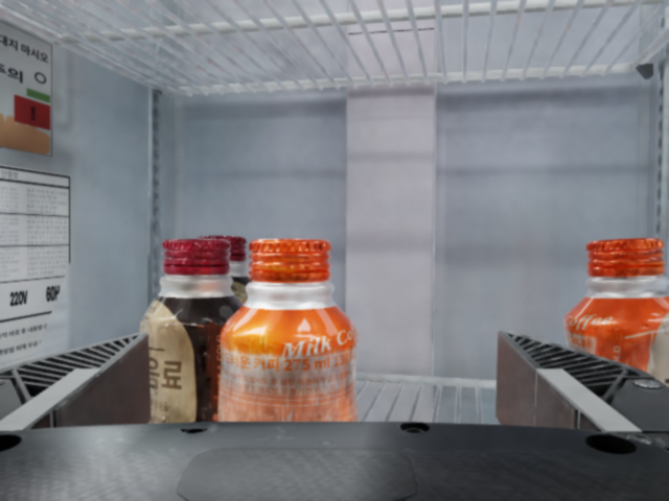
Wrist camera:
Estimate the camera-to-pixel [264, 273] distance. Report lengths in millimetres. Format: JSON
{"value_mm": 265}
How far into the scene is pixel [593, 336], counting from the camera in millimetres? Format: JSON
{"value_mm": 306}
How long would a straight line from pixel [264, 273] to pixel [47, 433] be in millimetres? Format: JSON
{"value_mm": 196}
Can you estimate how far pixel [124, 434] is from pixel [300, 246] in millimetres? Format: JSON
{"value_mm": 196}
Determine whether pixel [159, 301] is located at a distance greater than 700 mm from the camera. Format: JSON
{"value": false}
